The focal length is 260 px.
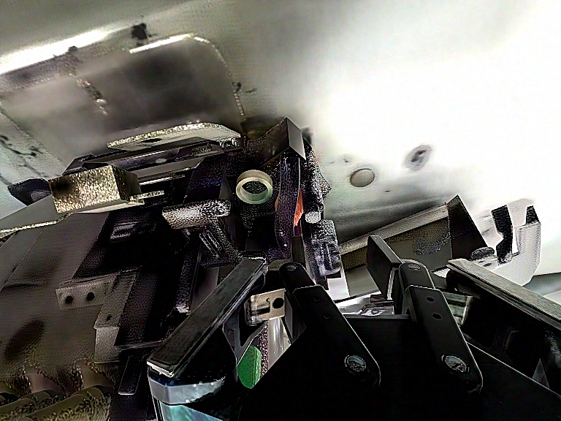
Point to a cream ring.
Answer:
(263, 196)

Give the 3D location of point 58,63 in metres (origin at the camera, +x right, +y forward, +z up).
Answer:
(-0.177, 0.209, 0.116)

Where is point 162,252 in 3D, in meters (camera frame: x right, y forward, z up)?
(-0.098, 0.219, -0.035)

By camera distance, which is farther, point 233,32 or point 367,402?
point 233,32

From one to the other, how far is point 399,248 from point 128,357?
1.052 feet

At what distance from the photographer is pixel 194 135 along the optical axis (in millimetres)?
181

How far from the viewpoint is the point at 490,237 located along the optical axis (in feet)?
1.325

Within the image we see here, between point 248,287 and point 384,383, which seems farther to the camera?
point 248,287

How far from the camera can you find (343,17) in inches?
7.58

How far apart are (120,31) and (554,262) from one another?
70.1 cm

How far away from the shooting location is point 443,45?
20.8 cm

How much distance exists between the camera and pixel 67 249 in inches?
10.09

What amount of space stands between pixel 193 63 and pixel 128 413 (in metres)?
0.247

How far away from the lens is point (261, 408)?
63 mm

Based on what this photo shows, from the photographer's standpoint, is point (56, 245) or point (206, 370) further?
point (56, 245)

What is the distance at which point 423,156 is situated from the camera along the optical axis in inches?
11.30

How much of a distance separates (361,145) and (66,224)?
32.6cm

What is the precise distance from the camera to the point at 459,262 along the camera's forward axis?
0.115 m
